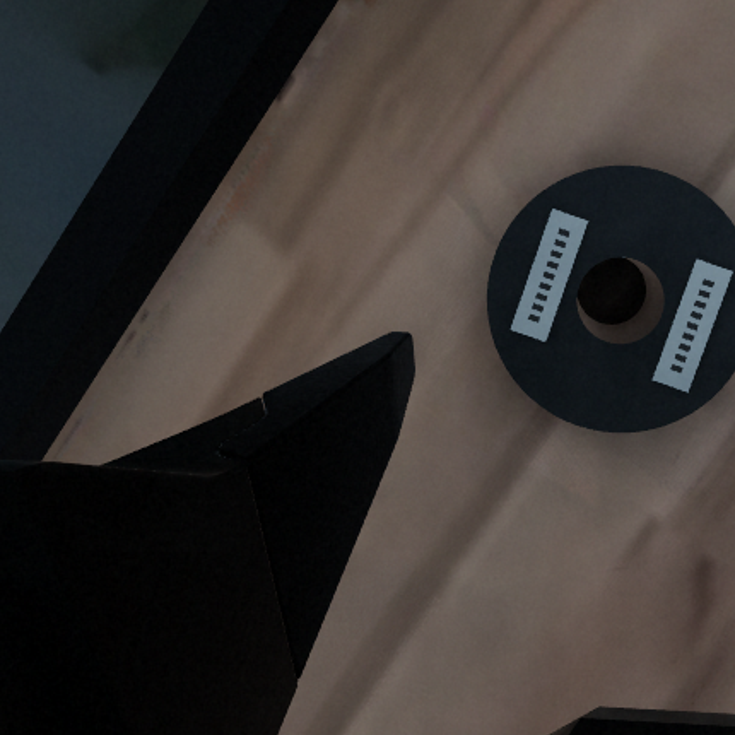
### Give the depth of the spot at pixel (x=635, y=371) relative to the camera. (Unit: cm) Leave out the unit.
12.9

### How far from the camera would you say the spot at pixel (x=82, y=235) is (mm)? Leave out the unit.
200

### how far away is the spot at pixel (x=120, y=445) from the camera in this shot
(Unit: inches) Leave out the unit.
9.3

